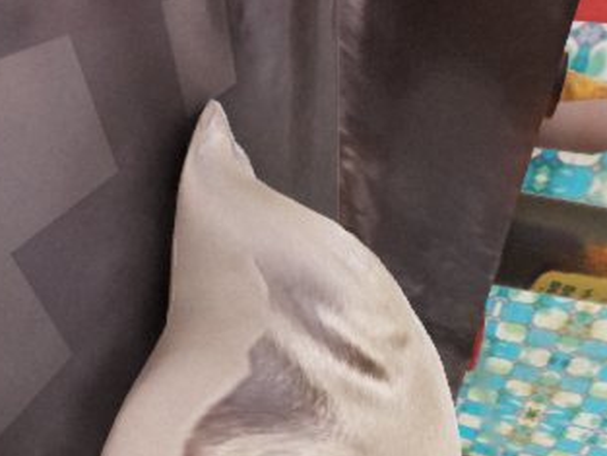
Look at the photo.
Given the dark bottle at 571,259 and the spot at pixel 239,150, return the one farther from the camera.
Farther: the dark bottle at 571,259

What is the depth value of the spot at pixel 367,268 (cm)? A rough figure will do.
Looks like 13 centimeters.

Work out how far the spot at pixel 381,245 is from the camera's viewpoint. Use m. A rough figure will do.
I'd estimate 0.35 meters.

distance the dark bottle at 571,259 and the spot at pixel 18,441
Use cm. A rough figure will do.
Around 33 centimeters.

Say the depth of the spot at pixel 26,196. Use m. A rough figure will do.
It's roughly 0.09 meters from the lens.

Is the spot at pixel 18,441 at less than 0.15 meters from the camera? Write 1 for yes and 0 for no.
1

